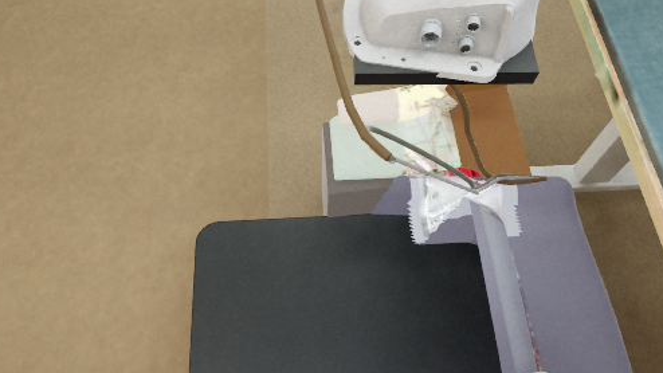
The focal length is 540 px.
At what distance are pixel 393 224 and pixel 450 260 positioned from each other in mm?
137

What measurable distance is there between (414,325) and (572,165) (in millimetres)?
663

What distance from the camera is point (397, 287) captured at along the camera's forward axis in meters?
1.08

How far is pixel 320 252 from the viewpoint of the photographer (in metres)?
1.11

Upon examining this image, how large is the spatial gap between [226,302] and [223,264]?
81 mm

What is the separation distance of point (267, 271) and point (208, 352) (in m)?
0.20

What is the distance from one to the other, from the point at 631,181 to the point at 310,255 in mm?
852

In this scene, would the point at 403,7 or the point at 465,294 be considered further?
the point at 465,294

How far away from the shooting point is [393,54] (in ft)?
2.02

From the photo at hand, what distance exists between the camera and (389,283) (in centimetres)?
108.4

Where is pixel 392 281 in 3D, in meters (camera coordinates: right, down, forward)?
(0.123, 0.192, 1.087)

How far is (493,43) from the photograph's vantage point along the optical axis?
1.949ft

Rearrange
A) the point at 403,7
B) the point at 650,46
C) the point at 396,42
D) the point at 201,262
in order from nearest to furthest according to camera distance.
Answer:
the point at 403,7
the point at 396,42
the point at 650,46
the point at 201,262

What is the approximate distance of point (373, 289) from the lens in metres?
1.08

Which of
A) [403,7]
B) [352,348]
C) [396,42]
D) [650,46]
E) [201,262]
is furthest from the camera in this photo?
[201,262]

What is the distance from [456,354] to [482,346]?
5.2 cm

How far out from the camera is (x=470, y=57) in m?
0.61

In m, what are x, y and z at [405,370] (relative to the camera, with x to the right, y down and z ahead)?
(0.139, 0.345, 1.000)

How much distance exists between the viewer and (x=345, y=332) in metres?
1.03

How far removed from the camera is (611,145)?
1233 millimetres

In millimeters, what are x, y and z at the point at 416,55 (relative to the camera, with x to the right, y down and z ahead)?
(95, -146, 616)

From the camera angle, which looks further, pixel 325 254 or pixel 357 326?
pixel 325 254

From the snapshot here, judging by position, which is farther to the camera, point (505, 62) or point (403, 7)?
point (505, 62)
